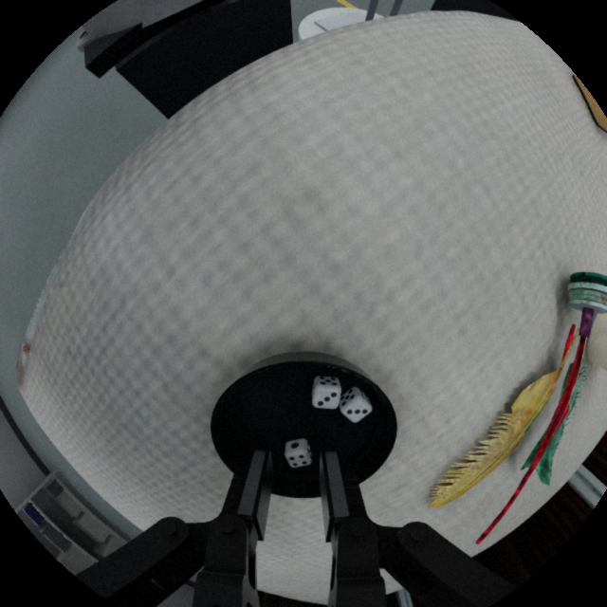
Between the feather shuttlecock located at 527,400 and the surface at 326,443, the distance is 14 cm.
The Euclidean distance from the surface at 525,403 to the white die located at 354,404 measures 13 cm.
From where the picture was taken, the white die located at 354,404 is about 9 cm away.
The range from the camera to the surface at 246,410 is 11 cm.
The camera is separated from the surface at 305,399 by 11 cm.
